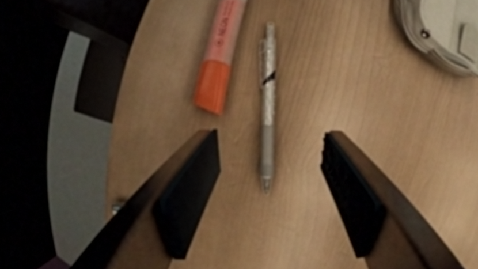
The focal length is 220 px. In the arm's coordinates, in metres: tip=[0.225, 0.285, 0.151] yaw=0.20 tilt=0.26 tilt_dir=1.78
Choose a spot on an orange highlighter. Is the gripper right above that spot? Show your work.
Orange highlighter: at (228, 16)
Where the gripper would land: (270, 137)
Error right in the image ~ -0.036 m
Error up in the image ~ 0.101 m
Image right, in the arm's axes = (cos(yaw), sin(yaw)) = (cos(0.20), sin(0.20)) = (0.980, 0.199)
Image up, in the arm's axes = (-sin(yaw), cos(yaw)) = (-0.199, 0.980)
Move = error right * image right + error up * image up = -0.036 * (0.980, 0.199) + 0.101 * (-0.199, 0.980) = (-0.055, 0.092) m
Goal = tip + move = (0.225, 0.285) + (-0.055, 0.092) = (0.170, 0.377) m
Distance to move = sqrt((-0.055)**2 + 0.092**2) = 0.107 m
Lined up (within 0.02 m)? 0.107 >= 0.02, so no
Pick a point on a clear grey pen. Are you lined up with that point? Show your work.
Clear grey pen: at (266, 154)
Where the gripper would land: (270, 137)
Error right in the image ~ -0.003 m
Error up in the image ~ -0.013 m
Image right, in the arm's axes = (cos(yaw), sin(yaw)) = (cos(0.20), sin(0.20)) = (0.980, 0.199)
Image up, in the arm's axes = (-sin(yaw), cos(yaw)) = (-0.199, 0.980)
Move = error right * image right + error up * image up = -0.003 * (0.980, 0.199) + (-0.013) * (-0.199, 0.980) = (0.000, -0.013) m
Goal = tip + move = (0.225, 0.285) + (0.000, -0.013) = (0.225, 0.272) m
Distance to move = sqrt(0.000**2 + (-0.013)**2) = 0.013 m
Lined up (within 0.02 m)? 0.013 < 0.02, so yes
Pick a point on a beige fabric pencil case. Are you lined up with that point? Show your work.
Beige fabric pencil case: at (454, 43)
Where the gripper would land: (270, 137)
Error right in the image ~ 0.171 m
Error up in the image ~ 0.095 m
Image right, in the arm's axes = (cos(yaw), sin(yaw)) = (cos(0.20), sin(0.20)) = (0.980, 0.199)
Image up, in the arm's axes = (-sin(yaw), cos(yaw)) = (-0.199, 0.980)
Move = error right * image right + error up * image up = 0.171 * (0.980, 0.199) + 0.095 * (-0.199, 0.980) = (0.149, 0.127) m
Goal = tip + move = (0.225, 0.285) + (0.149, 0.127) = (0.374, 0.412) m
Distance to move = sqrt(0.149**2 + 0.127**2) = 0.196 m
Lined up (within 0.02 m)? 0.196 >= 0.02, so no
